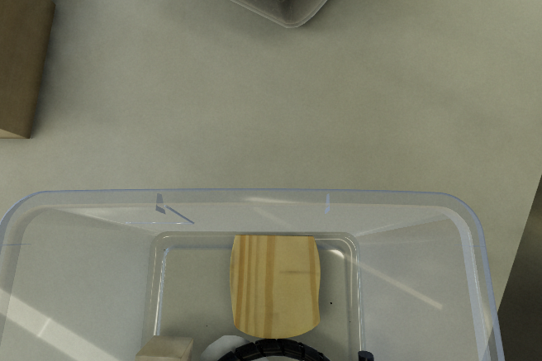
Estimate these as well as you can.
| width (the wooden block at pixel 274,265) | 6.3 centimeters |
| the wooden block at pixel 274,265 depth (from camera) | 21.2 centimeters |
